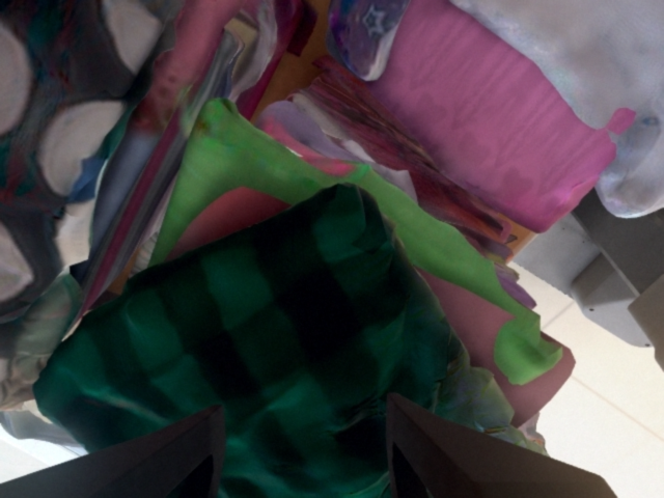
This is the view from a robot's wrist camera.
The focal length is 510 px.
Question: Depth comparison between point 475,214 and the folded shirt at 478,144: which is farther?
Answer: point 475,214

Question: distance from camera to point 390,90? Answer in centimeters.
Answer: 27.0 cm

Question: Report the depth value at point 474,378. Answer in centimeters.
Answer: 21.5 cm

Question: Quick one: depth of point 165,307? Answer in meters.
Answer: 0.214 m

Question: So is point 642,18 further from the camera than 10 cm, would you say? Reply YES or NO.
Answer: YES

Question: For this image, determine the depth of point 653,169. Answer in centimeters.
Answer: 25.8 cm

